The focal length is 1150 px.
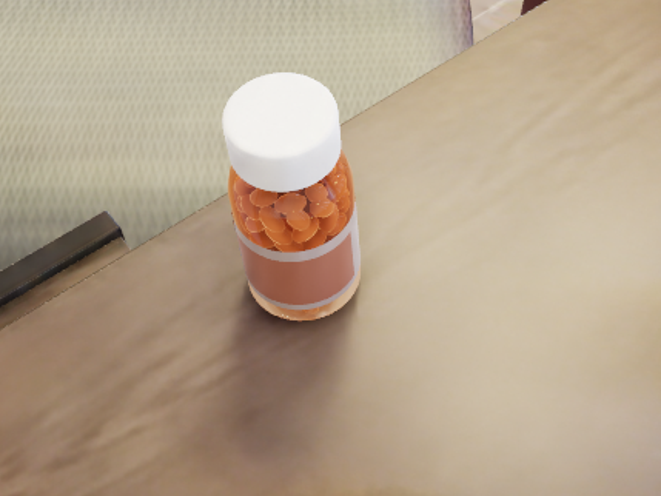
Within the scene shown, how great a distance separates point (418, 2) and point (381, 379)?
601 mm

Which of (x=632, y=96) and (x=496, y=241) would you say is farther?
(x=632, y=96)

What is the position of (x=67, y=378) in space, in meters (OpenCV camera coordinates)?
(-0.103, 0.051, 0.456)

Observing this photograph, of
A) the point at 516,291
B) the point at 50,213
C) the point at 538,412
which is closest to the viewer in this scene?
the point at 538,412

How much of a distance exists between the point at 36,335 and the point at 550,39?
272 mm

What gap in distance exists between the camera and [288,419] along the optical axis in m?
0.44

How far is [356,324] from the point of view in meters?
0.46

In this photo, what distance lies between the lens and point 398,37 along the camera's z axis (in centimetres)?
95.3

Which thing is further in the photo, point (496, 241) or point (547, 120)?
point (547, 120)

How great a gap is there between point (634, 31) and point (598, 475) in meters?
0.23

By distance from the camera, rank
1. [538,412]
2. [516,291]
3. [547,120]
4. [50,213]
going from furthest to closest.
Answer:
[50,213]
[547,120]
[516,291]
[538,412]

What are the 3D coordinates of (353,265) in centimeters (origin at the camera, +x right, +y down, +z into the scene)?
(0.9, 0.7, 45.0)

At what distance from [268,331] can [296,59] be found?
52.1 centimetres

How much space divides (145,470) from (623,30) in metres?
0.30

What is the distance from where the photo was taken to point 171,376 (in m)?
0.45

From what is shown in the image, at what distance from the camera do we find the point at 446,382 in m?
0.44

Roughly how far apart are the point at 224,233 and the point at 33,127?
47.6 cm

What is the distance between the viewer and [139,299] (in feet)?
1.56

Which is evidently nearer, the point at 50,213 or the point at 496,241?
the point at 496,241

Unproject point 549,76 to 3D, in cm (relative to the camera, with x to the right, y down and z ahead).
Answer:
(10.2, -8.0, 53.1)

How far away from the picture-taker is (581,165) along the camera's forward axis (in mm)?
499

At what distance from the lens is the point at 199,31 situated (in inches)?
38.57

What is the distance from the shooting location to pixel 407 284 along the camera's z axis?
470mm
